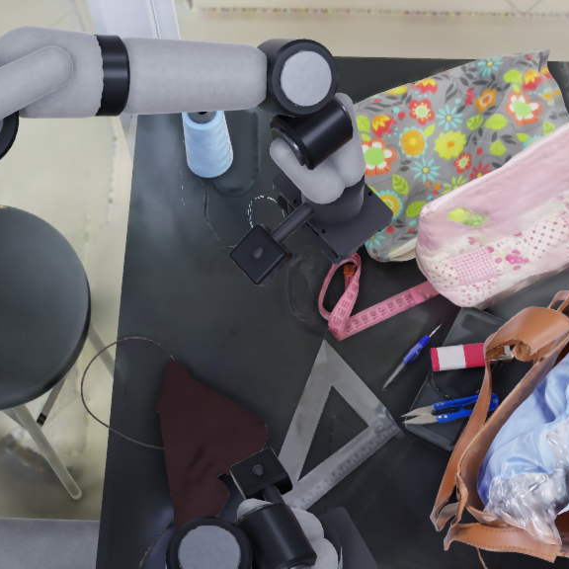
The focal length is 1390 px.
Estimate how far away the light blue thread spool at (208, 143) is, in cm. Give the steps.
Actual size ≈ 4.7 cm
Opposite edges: (185, 146), (230, 141)
Apparent size = √((230 - 185)² + (146 - 141)²) = 45 px
Distance from the camera = focal length · actual size / apparent size = 1390 · 4.7 / 45 = 145.2 cm
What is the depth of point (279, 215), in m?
1.493
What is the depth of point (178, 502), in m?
1.345
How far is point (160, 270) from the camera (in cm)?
147.7
